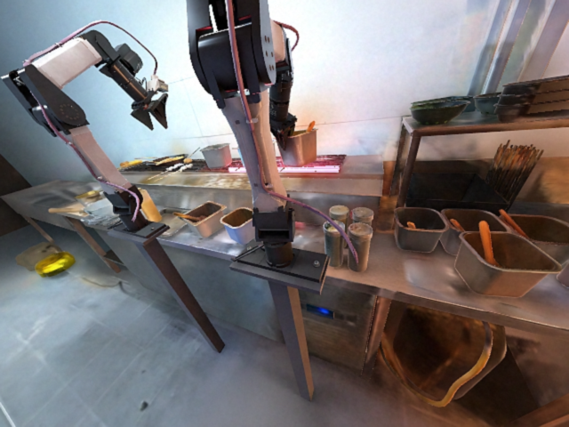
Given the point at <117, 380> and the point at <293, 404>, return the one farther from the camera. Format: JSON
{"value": "point at <117, 380>"}
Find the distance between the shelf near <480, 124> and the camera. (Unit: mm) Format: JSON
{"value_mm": 494}
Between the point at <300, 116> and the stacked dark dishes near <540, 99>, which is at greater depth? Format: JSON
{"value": "point at <300, 116>"}
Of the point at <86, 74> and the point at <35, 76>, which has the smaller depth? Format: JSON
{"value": "point at <35, 76>"}
